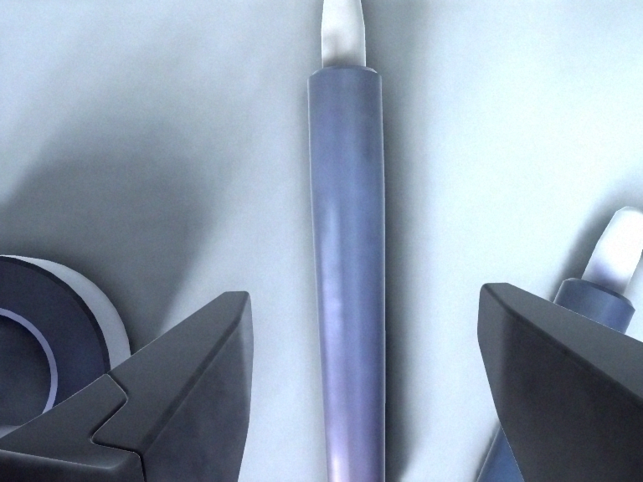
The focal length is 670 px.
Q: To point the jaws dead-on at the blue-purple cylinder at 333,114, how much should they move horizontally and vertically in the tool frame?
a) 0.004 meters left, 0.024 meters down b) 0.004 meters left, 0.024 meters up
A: b) 0.004 meters left, 0.024 meters up
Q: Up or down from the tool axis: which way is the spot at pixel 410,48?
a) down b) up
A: b) up
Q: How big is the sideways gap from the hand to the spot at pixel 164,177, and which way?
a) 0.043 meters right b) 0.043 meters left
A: b) 0.043 meters left
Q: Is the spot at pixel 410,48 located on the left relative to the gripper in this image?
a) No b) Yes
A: a) No
